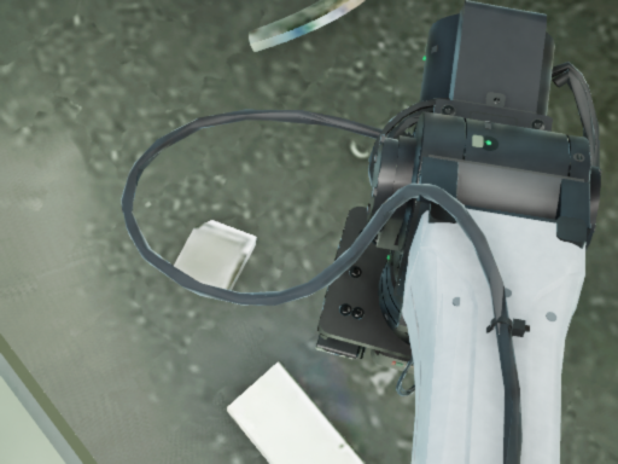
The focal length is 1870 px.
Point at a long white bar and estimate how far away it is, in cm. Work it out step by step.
Position in the image: (286, 427)
Edge pixels: (266, 459), (322, 412)
Size in the image = √((322 - 266)² + (459 - 412)²) = 73 px
Actual size ≈ 3.9 cm
Depth = focal length · actual size / size in the image = 1870 · 3.9 / 73 = 99.9 cm
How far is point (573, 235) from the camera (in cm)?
69.1
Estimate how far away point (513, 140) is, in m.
0.721
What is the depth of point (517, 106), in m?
0.784
